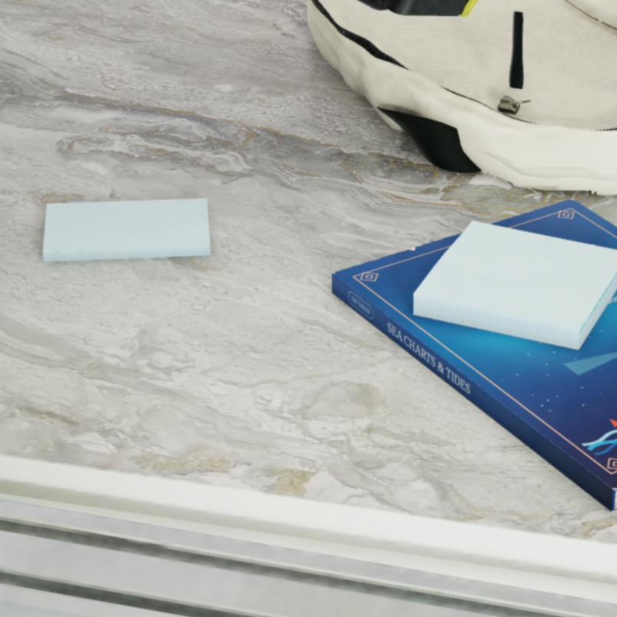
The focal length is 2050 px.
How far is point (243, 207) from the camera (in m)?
1.006
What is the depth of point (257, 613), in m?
0.740
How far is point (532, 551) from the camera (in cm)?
79.0
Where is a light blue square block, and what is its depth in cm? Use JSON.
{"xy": [490, 275], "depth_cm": 91.1}
